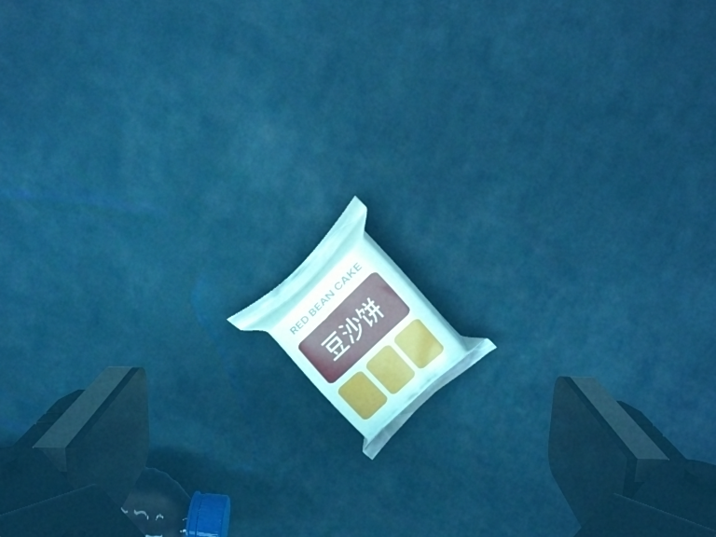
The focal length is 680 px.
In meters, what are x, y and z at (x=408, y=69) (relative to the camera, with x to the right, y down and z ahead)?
(0.026, -0.102, 0.348)

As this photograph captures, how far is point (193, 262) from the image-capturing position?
0.371 metres

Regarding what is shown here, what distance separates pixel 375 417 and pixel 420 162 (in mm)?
137

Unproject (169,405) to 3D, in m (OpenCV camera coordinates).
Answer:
(-0.108, 0.078, 0.390)

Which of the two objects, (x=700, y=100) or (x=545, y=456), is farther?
(x=545, y=456)

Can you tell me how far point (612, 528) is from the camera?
0.078 metres

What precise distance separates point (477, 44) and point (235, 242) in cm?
16.3

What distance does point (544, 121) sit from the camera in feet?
1.163

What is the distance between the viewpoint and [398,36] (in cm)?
34.4

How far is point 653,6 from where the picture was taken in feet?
1.121

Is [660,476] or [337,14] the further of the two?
[337,14]

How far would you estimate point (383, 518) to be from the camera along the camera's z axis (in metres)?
0.408

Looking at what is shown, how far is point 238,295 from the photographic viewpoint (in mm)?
375

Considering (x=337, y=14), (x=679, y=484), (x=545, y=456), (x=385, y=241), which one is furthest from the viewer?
(x=545, y=456)

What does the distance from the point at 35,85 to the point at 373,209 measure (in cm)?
18.4

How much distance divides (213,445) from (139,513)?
5.7 centimetres

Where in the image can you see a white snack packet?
(390, 360)

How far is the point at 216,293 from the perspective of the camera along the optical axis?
0.375 m
